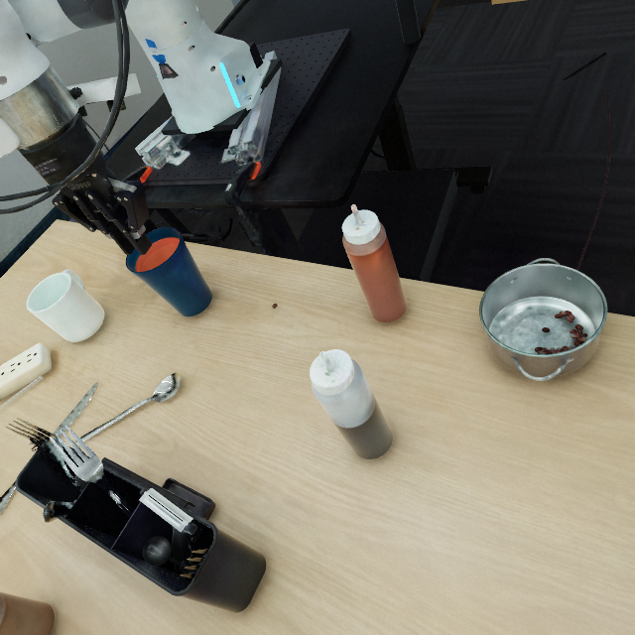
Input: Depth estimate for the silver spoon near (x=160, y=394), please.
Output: Around 69.3 centimetres.
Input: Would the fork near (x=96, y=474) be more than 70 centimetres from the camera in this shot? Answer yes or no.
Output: No.
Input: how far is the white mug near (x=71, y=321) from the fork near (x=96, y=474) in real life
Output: Around 34.9 centimetres.
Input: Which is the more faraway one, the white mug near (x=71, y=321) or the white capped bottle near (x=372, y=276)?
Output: The white mug.
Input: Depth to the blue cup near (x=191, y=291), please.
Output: Around 73.0 centimetres.
